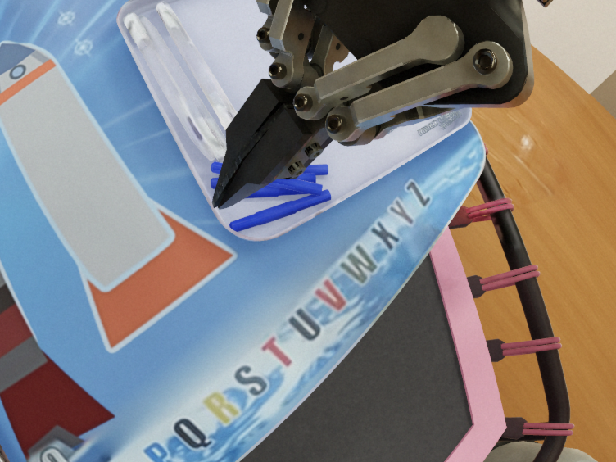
A straight line from the blue stepped cylinder at pixel x=289, y=210 to the pen barrel at pixel x=214, y=133 would be 57 millimeters long.
The depth of the pen barrel at pixel x=214, y=133 is 197 millimeters.
The direct distance between the spot at x=252, y=6 and the spot at x=321, y=78 works out to 196 millimeters.
The distance from the camera to the blue stepped cylinder at pixel x=289, y=210 is 200 millimeters.
From the viewpoint of this photo, the spot at x=219, y=170 is 193 millimeters away.
The spot at x=319, y=66 is at a depth of 123 millimeters.
From the viewpoint of this photo, the spot at x=403, y=49 is 81 millimeters away.
The camera's distance to the spot at x=346, y=136 comes out to 104 millimeters.
